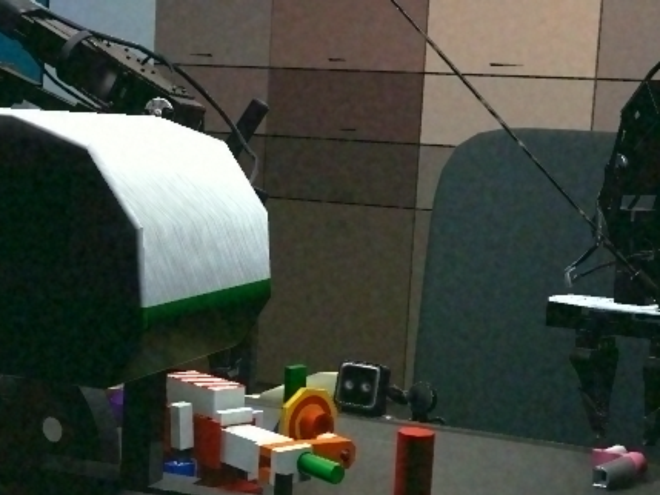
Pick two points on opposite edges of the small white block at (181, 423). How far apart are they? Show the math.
Actual size ≈ 4.9 cm
Edges: (180, 402), (183, 463)
Size in pixels = √((183 − 180)² + (463 − 402)²) = 61 px
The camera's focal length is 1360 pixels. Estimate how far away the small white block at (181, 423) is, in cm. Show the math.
Depth = focal length × actual size / size in pixels = 1360 × 4.9 / 61 = 109.2 cm
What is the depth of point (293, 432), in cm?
110.4
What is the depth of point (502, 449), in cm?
124.6
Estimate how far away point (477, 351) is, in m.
1.928
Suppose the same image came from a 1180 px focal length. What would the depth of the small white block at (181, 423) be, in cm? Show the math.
Depth = focal length × actual size / size in pixels = 1180 × 4.9 / 61 = 94.8 cm
